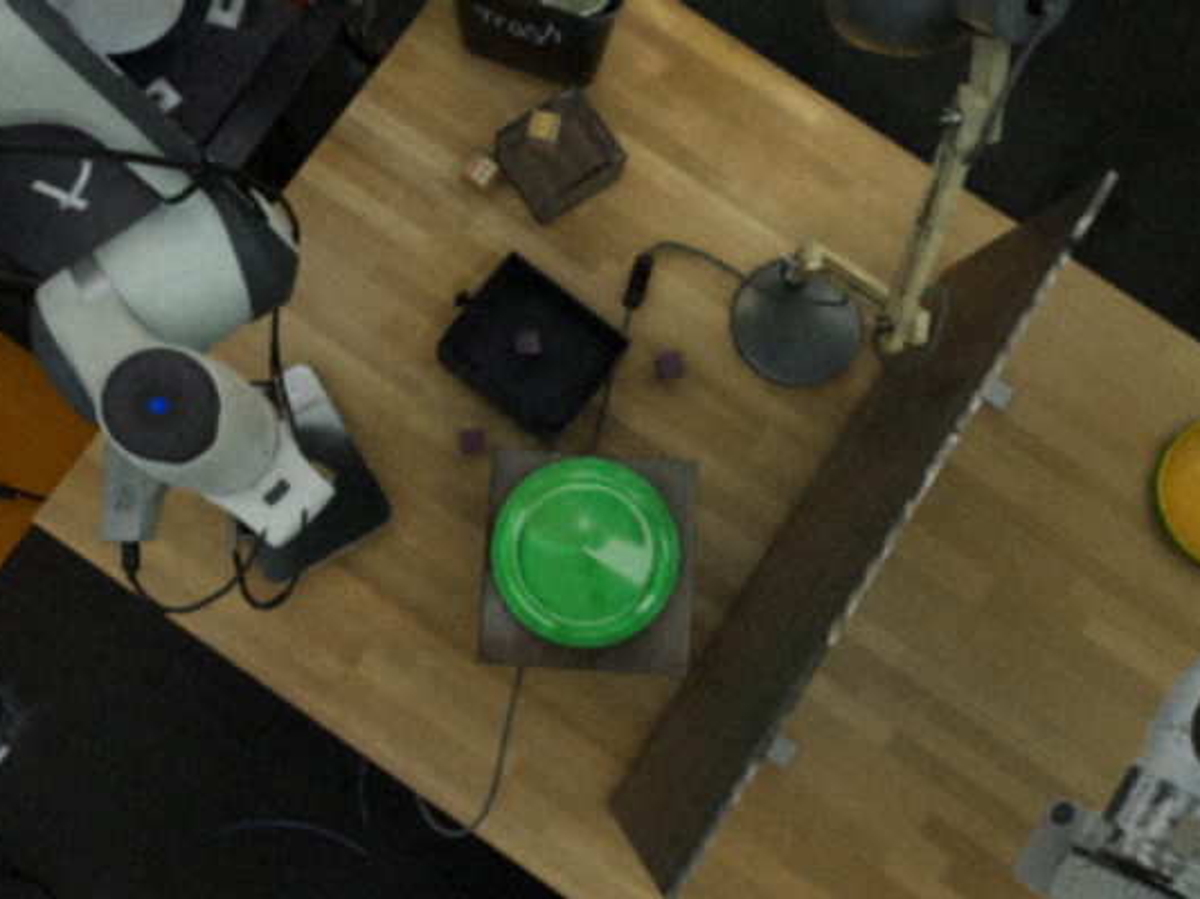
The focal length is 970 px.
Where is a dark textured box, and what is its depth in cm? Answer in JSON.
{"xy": [568, 183], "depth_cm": 105.2}
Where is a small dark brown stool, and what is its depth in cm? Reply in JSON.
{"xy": [676, 487], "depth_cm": 92.6}
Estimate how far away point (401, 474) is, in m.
1.062
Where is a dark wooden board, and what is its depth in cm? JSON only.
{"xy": [660, 830], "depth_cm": 83.1}
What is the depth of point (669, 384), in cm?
108.8
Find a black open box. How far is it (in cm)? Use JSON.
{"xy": [467, 350], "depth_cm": 107.5}
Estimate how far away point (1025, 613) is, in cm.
107.0
